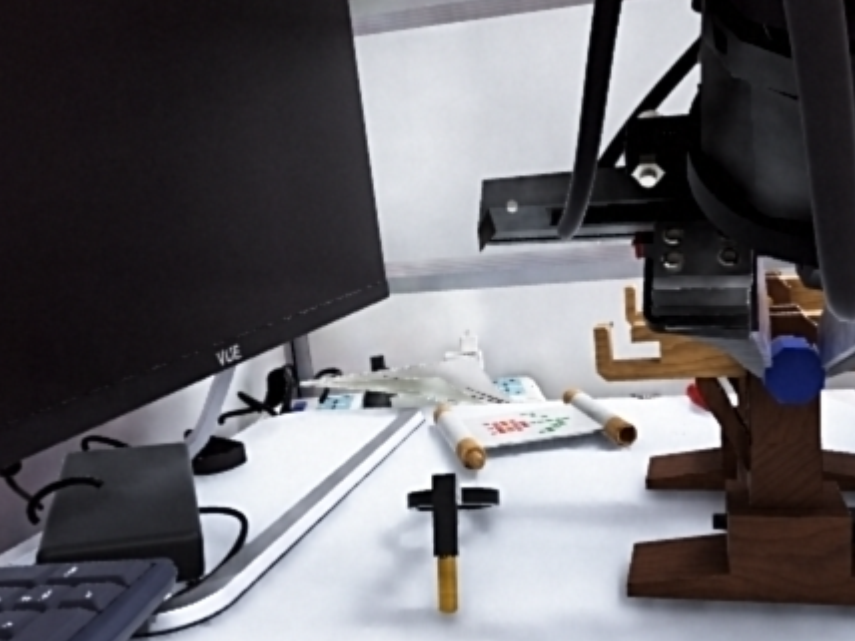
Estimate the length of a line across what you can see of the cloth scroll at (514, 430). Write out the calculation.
Actual size ≈ 11.4 cm
Endpoints: (446, 439), (620, 417)
Size in the image = √((620 - 446)² + (439 - 417)²) = 175 px
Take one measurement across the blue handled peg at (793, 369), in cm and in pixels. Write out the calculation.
Actual size ≈ 2.2 cm
Endpoints: (793, 337), (793, 402)
Size in the image = 402 - 337 = 65 px
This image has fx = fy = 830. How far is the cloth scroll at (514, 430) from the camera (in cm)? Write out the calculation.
Depth = focal length · actual size / size in the image = 830 · 11.4 / 175 = 54.1 cm
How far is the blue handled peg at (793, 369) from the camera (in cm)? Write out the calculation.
Depth = focal length · actual size / size in the image = 830 · 2.2 / 65 = 28.1 cm
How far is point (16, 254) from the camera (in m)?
0.323
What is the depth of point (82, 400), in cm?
35.2
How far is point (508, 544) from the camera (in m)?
0.403
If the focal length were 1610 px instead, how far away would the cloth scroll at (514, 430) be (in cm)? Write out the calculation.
Depth = focal length · actual size / size in the image = 1610 · 11.4 / 175 = 104.9 cm
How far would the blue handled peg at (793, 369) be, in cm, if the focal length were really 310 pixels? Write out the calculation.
Depth = focal length · actual size / size in the image = 310 · 2.2 / 65 = 10.5 cm
